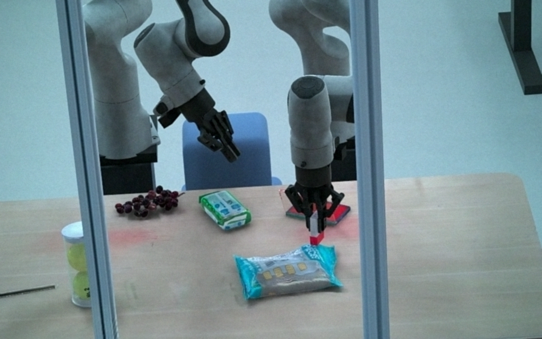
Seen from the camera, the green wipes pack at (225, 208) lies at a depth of 15 ft.
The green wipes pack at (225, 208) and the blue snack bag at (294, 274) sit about 1 ft from each other.
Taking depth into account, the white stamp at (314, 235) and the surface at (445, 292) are 1 ft apart.
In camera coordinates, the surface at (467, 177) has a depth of 15 ft.
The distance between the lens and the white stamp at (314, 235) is 14 ft.
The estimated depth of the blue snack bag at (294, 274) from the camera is 14 ft.
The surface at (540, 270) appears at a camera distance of 14 ft.
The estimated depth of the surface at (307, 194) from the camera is 14 ft.
